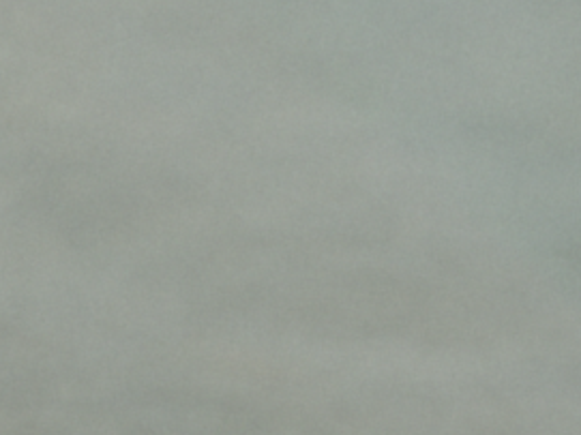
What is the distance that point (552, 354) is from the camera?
1.687 feet

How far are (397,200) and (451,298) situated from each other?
1.30 inches

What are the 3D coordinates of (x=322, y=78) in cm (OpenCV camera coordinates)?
(0.8, -3.4, 47.9)

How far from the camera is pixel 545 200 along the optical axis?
1.587 feet

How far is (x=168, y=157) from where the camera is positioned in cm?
50.9

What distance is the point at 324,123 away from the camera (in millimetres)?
487

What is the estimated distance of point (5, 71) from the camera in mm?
506

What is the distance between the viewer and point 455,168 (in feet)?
1.59

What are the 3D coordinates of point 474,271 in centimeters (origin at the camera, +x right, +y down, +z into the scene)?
(4.6, 1.3, 50.4)

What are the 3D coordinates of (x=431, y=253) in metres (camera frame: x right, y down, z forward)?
(0.036, 0.009, 0.504)

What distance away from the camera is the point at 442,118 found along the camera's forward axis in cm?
47.7

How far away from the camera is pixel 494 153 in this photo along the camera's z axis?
0.48 meters

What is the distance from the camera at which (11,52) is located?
1.644ft
